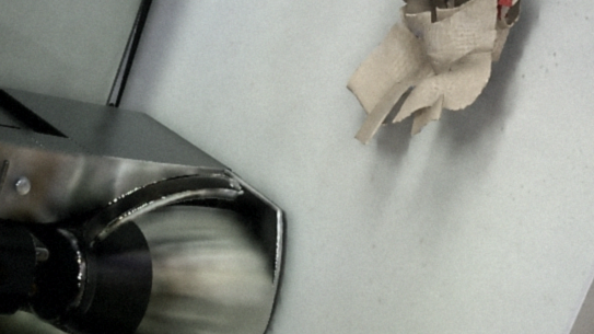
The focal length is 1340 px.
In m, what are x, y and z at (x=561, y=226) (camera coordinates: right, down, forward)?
(0.202, 0.045, 1.042)

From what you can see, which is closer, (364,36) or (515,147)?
(515,147)

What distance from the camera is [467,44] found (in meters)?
1.032

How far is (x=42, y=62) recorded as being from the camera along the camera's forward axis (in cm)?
138.3

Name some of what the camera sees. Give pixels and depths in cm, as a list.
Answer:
- crumpled beige wad (451,60): 104.6 cm
- steel coffee carafe (221,289): 118.5 cm

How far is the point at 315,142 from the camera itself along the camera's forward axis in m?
1.235

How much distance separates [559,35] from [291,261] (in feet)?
1.090

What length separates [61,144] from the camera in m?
1.153

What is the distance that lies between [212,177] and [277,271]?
0.395 ft

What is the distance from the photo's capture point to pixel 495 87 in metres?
1.101

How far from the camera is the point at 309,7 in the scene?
49.68 inches

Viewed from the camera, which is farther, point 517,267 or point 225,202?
point 225,202

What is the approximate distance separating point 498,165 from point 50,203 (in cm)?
37.6

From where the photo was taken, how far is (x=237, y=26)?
52.30 inches

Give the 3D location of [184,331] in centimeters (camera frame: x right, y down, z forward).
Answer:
(-9.9, 14.4, 117.4)

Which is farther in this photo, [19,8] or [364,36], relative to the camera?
[19,8]

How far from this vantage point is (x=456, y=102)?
1022 mm

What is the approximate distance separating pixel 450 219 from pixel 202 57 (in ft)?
1.192
